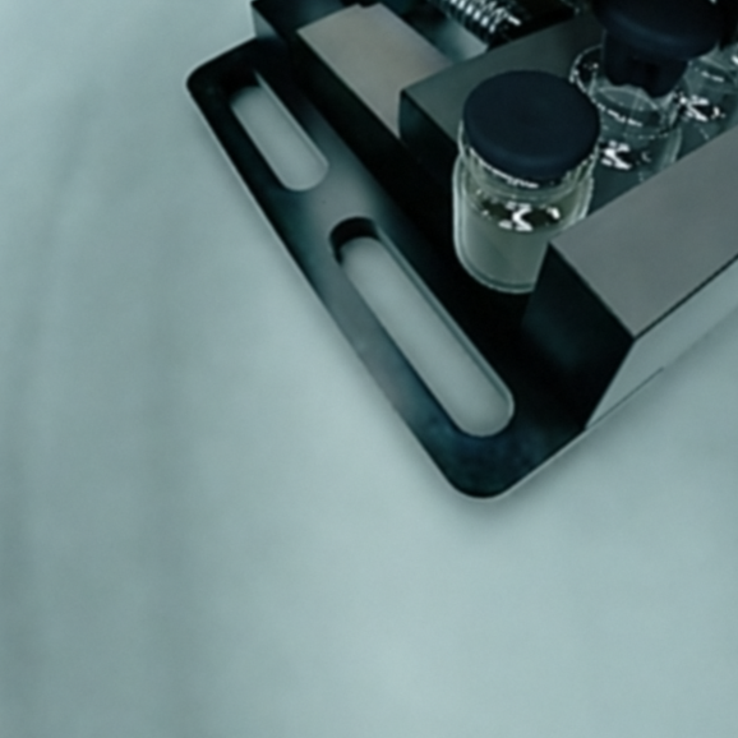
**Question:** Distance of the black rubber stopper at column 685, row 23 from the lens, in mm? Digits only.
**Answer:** 57

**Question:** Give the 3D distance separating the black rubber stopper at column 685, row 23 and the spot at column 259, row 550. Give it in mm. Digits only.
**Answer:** 118

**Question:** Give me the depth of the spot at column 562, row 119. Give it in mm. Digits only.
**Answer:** 68

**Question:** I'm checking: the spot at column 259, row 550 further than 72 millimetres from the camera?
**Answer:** yes

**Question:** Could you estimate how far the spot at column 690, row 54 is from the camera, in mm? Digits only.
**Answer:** 57

